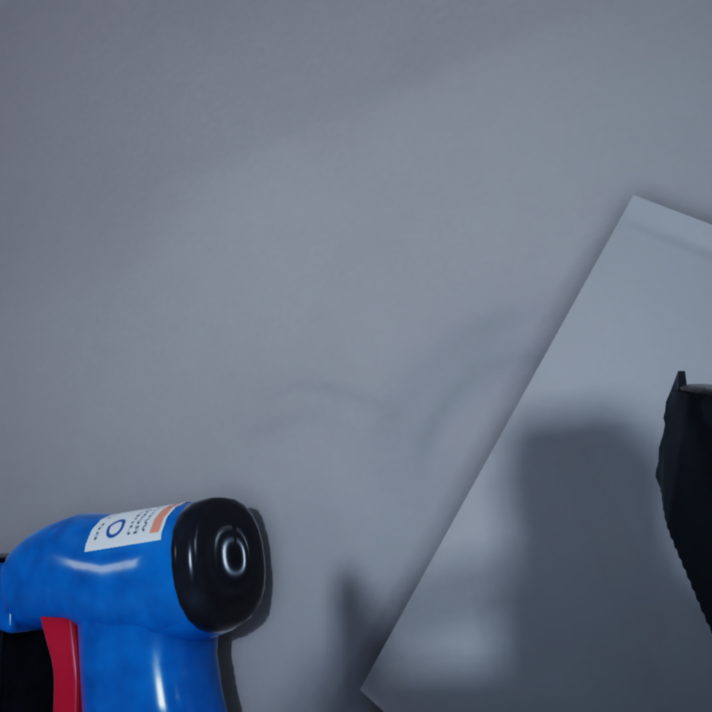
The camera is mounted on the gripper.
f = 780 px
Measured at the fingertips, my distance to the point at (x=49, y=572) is 0.215 m.
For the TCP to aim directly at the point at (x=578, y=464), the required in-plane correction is 0.066 m to the right and 0.063 m down.
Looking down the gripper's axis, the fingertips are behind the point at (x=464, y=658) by 0.093 m.
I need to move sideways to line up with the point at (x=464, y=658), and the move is 0.035 m to the right.
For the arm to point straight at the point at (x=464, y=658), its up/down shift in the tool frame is 0.116 m down.
